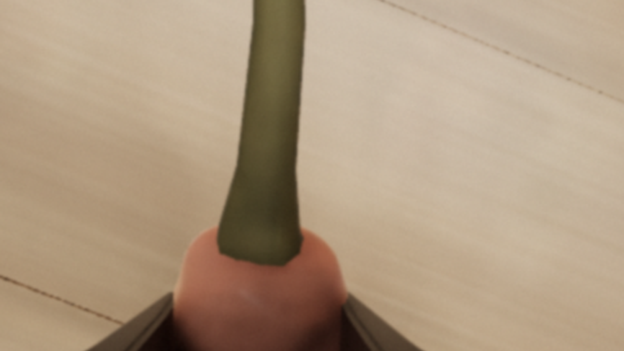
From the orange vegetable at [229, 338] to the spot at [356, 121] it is 13 centimetres.
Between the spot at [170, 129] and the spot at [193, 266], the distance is 12 centimetres.
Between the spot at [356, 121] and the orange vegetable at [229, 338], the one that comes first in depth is the orange vegetable at [229, 338].
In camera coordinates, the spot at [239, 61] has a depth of 21 centimetres.
